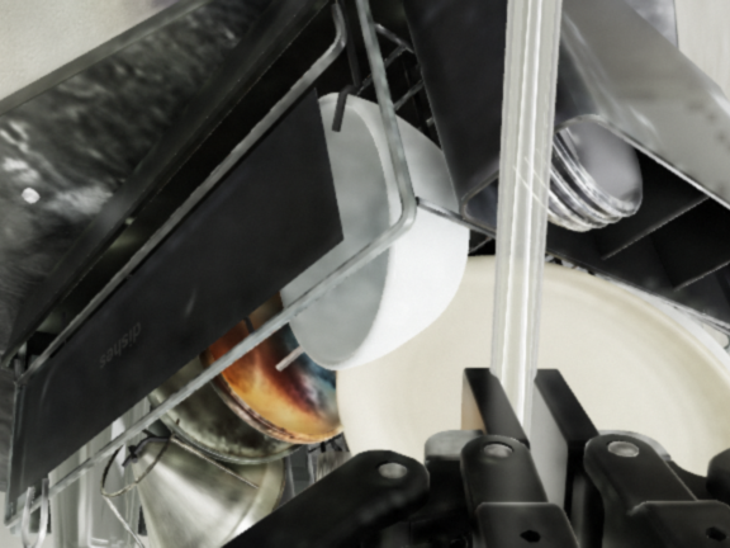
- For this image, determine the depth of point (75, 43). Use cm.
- 38.4 centimetres or so.
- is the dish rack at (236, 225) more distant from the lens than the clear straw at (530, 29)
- Yep
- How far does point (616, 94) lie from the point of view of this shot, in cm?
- Roughly 25.4 centimetres.
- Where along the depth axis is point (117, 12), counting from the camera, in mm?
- It's 380 millimetres away.
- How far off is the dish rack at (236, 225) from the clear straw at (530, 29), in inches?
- Approximately 8.3 inches.
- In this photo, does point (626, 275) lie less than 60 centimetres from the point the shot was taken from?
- Yep
